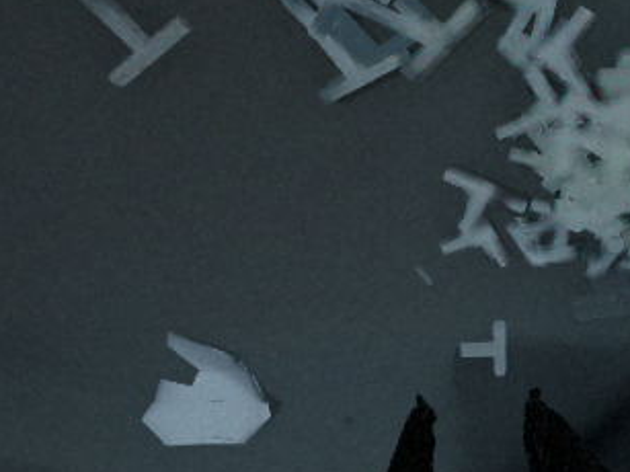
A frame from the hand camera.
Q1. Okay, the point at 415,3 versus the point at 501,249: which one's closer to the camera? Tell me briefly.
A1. Closer: the point at 415,3

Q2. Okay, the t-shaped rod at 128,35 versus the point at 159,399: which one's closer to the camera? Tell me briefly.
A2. Closer: the t-shaped rod at 128,35

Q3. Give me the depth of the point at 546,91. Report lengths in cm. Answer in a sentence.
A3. I'd say 8.1 centimeters.

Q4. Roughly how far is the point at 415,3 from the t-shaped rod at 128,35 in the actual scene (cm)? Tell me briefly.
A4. Roughly 5.2 centimeters.

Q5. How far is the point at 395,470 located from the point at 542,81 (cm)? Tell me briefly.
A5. Somewhere around 7.4 centimeters.

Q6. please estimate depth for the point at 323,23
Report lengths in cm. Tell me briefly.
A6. Roughly 8.1 centimeters.

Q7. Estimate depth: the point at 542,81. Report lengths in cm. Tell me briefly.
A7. About 8.0 centimeters from the camera.

